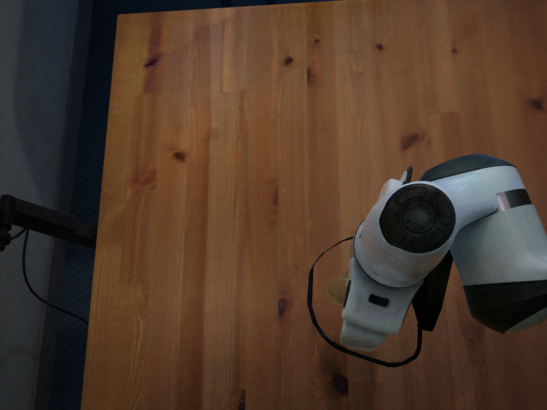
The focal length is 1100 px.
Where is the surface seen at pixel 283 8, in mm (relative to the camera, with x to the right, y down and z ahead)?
(17, -332, 1852)

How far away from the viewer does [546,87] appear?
67.52 inches

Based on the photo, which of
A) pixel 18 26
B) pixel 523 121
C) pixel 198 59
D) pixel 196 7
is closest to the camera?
pixel 523 121

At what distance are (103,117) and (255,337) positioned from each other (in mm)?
1303

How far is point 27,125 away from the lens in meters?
2.29

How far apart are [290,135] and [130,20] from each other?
376 mm

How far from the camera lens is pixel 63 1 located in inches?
103.78

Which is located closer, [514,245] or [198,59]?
[514,245]

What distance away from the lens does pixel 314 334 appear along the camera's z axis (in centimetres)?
152.3

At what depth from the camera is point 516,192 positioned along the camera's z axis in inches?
43.17

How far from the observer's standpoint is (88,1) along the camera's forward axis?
286.1 centimetres

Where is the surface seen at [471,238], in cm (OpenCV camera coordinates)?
(19.6, 3.3, 108.8)

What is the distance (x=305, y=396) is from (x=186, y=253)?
288mm

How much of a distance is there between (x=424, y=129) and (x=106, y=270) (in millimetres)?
530

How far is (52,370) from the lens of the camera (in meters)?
2.34

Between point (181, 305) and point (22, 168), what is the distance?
31.46 inches

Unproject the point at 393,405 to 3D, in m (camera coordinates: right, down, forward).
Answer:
(0.160, 0.267, 1.458)

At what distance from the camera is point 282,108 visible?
174.0cm

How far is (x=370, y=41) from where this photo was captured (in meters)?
1.80

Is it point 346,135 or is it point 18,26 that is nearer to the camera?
point 346,135

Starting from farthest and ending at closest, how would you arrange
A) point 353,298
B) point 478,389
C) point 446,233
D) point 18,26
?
point 18,26, point 478,389, point 353,298, point 446,233

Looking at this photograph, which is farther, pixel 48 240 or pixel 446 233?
pixel 48 240

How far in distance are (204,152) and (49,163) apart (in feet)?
2.73
